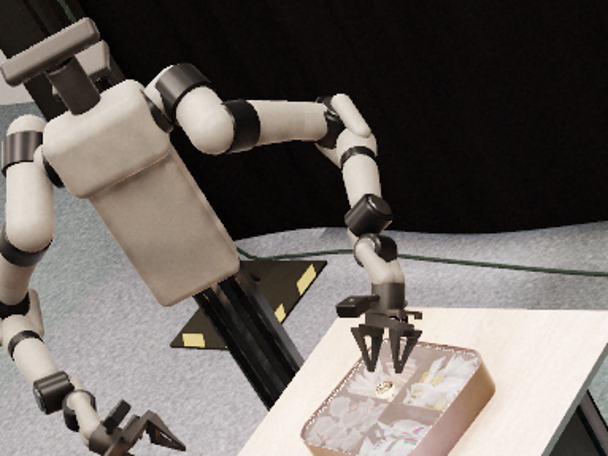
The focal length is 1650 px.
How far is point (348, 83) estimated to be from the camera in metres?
4.164

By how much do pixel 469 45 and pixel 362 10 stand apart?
287mm

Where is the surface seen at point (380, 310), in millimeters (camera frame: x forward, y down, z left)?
(2670, 133, -123)

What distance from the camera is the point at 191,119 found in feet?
9.140

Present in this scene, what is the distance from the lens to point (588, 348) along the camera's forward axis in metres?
2.638

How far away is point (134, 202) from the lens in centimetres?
290.8

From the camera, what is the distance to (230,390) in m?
4.214

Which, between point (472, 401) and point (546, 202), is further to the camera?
point (546, 202)

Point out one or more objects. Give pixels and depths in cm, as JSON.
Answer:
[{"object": "brown tea box", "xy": [453, 428], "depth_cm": 259.5}]

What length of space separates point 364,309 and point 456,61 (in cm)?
147.5

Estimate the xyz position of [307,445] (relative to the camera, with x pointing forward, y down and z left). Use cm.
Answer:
(268.7, 35.4, -0.5)

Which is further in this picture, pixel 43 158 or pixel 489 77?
pixel 489 77

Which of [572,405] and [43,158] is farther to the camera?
[43,158]

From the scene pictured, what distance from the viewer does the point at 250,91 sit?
4483 millimetres

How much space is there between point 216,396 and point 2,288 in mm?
1318

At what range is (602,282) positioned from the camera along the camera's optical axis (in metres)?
3.827

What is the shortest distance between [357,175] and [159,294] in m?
0.459

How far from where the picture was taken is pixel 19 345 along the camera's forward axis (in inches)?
115.92
